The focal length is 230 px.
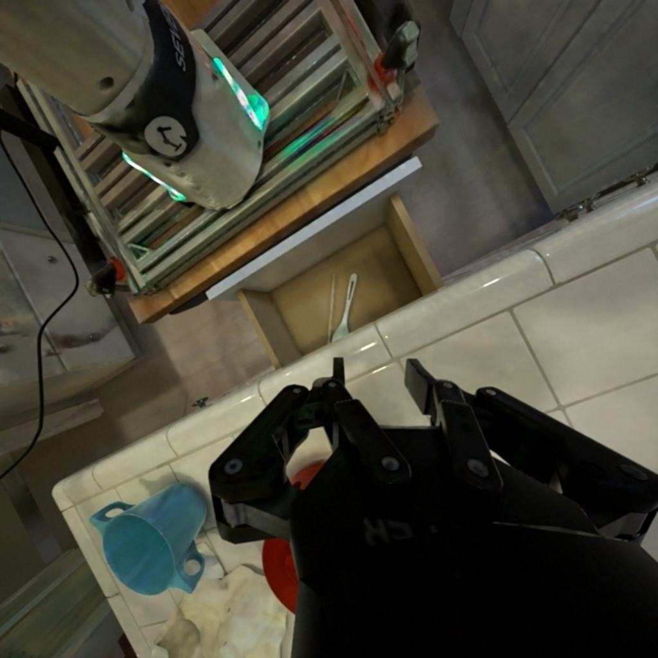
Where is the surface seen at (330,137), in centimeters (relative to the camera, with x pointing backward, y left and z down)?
(-30.0, -0.2, -25.5)

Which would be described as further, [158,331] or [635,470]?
[158,331]

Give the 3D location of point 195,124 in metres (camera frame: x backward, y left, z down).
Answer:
(-0.221, 0.131, -0.201)

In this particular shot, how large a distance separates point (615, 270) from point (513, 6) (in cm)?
105.8

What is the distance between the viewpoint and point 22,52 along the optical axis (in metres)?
0.141

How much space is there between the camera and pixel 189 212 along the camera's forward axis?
0.387 meters

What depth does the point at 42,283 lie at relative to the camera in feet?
3.652

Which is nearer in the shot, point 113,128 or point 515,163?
point 113,128

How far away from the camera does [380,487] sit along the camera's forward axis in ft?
0.209

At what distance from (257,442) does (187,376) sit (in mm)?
1590

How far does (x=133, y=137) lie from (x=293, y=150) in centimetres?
18.2

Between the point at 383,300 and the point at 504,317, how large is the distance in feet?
0.716

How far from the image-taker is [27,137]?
356mm

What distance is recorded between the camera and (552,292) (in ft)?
0.662

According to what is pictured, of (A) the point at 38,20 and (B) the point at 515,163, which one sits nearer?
(A) the point at 38,20

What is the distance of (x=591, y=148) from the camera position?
2.151 ft

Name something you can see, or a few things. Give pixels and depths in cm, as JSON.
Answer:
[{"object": "drawer", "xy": [284, 275], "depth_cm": 41.1}, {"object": "blue cup", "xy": [146, 568], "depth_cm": 26.9}]

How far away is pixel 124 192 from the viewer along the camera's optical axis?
376mm
